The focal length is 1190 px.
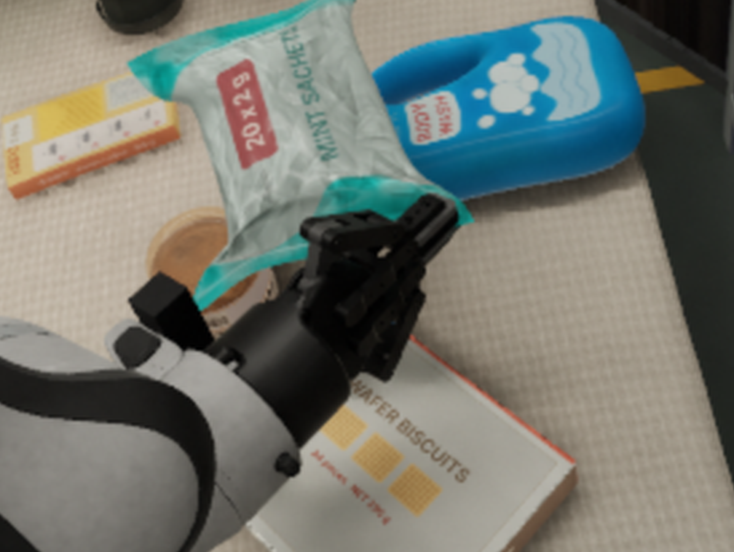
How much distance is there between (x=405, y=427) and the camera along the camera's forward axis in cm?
77.5

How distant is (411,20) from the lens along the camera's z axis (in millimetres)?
1019

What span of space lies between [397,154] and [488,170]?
0.470ft

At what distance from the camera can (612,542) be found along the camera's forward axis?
0.738 meters

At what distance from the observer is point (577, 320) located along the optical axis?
82.8 centimetres

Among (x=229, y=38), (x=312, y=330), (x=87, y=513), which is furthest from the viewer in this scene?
(x=229, y=38)

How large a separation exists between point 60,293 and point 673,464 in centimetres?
48.1

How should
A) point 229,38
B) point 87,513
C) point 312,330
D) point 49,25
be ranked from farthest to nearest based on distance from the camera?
point 49,25 → point 229,38 → point 312,330 → point 87,513

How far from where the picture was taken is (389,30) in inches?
40.04

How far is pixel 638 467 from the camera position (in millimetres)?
760

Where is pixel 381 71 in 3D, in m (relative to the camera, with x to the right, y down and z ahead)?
(0.012, -0.159, 0.918)

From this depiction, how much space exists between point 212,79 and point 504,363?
27.6 centimetres

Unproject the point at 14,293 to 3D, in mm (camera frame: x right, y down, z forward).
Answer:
(-277, 14, 941)

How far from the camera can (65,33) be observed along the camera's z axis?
1097mm

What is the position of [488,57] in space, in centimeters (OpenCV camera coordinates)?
(9.2, -16.6, 89.8)

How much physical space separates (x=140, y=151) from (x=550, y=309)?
37.6cm

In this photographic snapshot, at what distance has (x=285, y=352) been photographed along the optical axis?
62.2 centimetres

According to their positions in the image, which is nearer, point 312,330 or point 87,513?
point 87,513

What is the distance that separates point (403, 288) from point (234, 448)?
0.496ft

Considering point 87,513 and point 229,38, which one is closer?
point 87,513

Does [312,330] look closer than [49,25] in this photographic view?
Yes

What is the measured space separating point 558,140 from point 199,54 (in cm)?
26.0

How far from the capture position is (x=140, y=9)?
1049 mm
